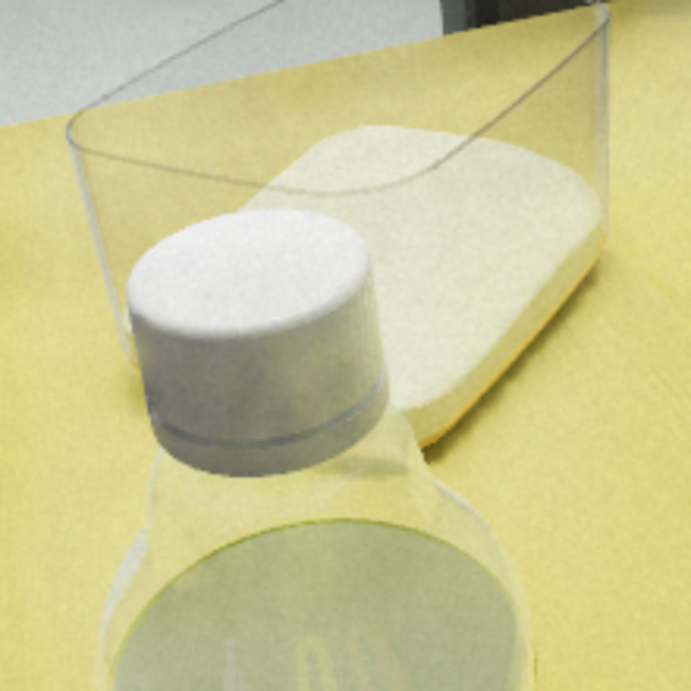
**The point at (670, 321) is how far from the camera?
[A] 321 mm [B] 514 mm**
[B] 514 mm

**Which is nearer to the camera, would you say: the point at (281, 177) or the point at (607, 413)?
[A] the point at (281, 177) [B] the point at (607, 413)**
[B] the point at (607, 413)

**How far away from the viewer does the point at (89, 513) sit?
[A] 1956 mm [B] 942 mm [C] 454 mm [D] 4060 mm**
[C] 454 mm

